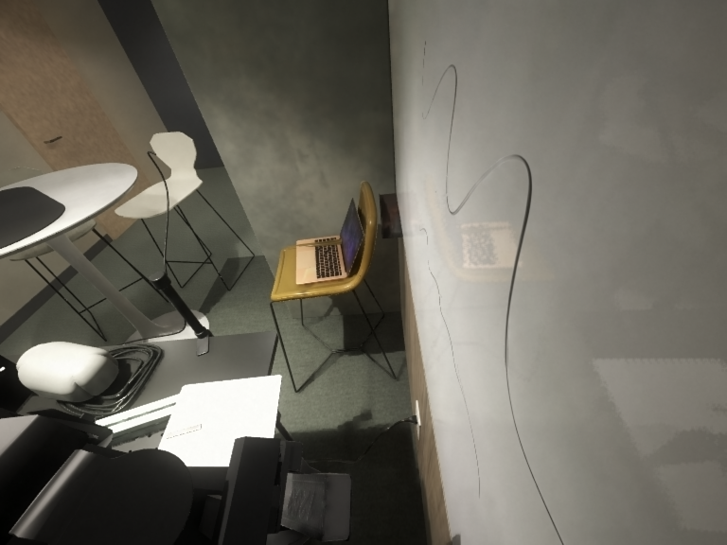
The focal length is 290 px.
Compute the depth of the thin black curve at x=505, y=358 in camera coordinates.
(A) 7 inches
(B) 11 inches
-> (A) 7 inches
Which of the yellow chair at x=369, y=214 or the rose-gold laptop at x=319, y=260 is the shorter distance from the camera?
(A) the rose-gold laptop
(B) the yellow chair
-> (B) the yellow chair
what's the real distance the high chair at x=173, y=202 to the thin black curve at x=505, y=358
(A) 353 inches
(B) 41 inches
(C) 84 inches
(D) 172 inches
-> (C) 84 inches
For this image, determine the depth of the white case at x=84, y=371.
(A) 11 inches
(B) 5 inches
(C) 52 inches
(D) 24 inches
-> (D) 24 inches
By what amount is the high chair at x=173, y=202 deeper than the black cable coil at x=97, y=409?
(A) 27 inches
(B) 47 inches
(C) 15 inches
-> (B) 47 inches
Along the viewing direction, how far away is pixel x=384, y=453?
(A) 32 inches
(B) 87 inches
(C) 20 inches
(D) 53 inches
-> (D) 53 inches
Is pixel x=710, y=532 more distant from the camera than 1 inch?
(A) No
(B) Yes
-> (B) Yes
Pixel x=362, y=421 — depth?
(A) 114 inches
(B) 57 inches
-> (B) 57 inches
